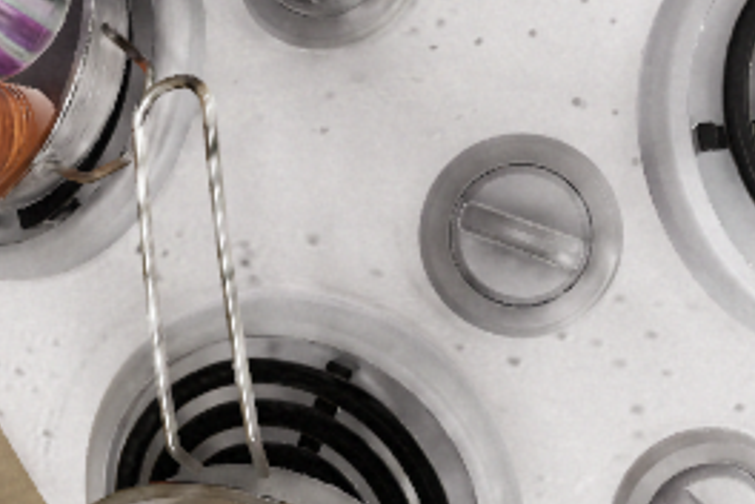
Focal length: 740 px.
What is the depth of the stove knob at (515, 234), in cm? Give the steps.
Real size: about 3.4 cm
Edges: (452, 234), (589, 234)
Size in pixels = 589 - 452 = 137 px
Distance = focal length * real size / size in pixels = 740 * 3.4 / 137 = 18.4 cm
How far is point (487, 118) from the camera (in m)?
0.194
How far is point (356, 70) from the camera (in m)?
0.196
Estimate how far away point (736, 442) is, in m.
0.188
